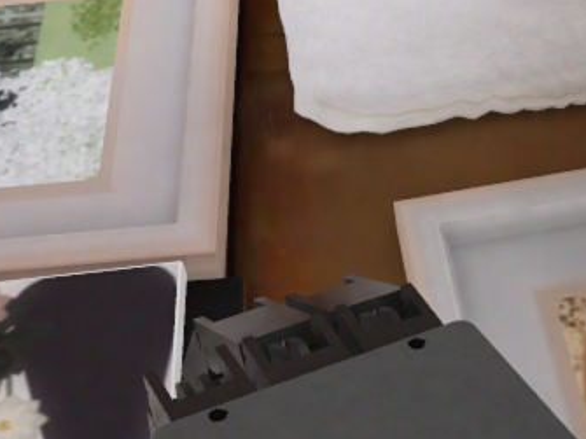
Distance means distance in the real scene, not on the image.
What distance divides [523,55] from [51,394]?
0.992 ft

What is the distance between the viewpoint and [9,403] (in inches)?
22.65

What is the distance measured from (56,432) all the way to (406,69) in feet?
0.89

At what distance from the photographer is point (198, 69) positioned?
0.69 m

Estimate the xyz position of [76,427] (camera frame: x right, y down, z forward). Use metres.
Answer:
(-0.086, 0.083, 0.562)

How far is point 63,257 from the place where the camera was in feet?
2.04

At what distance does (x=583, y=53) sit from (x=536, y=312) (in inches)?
6.82

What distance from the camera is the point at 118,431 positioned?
0.56m

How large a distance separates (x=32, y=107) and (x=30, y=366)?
171 millimetres

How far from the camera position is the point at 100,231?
0.63 meters

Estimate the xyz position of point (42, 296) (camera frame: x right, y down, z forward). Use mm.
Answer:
(-108, 33, 609)

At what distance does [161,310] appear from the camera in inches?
23.34

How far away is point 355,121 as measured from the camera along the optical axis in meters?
0.69

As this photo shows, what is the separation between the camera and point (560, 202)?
2.052ft

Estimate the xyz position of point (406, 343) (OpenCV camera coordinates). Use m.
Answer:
(0.032, 0.035, 0.385)

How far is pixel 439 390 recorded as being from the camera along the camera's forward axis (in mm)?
367
